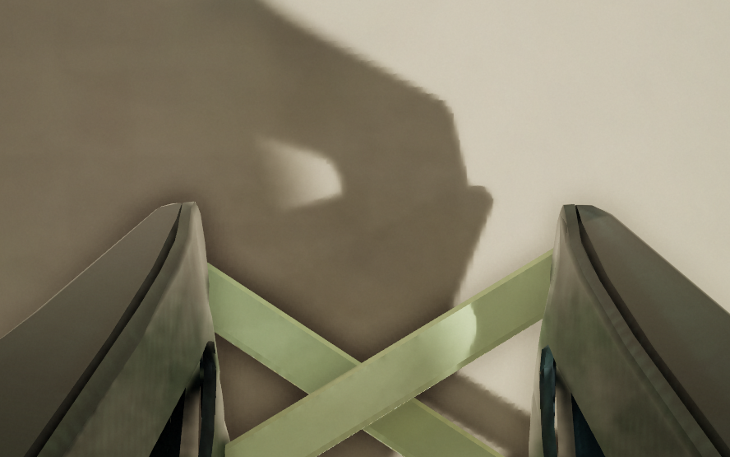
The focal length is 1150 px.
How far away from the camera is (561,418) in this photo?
0.097m

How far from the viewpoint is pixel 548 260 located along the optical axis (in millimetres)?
101

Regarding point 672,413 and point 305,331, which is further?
point 305,331

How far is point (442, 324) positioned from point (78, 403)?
0.147ft

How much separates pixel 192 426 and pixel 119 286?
2.4 cm

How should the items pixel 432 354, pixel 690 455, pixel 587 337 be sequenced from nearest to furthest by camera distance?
1. pixel 690 455
2. pixel 587 337
3. pixel 432 354

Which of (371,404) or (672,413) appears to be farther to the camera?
(371,404)

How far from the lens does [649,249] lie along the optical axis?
0.281 feet

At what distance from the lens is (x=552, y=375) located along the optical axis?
0.302ft

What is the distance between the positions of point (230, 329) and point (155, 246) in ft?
0.060

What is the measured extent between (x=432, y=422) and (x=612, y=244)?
2.4cm

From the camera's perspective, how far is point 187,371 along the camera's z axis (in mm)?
82

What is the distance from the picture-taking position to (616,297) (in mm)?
77

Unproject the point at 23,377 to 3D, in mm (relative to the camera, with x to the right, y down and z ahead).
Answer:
(-19, 8, 63)

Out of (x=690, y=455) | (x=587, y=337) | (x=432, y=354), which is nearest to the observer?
(x=690, y=455)

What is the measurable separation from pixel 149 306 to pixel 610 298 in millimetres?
30

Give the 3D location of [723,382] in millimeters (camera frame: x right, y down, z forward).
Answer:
(20, 9, 63)

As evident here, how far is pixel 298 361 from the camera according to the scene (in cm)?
10.1

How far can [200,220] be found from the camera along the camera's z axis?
97 mm

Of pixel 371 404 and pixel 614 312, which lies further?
pixel 371 404

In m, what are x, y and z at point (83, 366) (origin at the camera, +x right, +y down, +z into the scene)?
(-0.016, 0.008, 0.065)

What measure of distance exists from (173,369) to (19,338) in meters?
0.013

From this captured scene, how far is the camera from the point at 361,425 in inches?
3.82
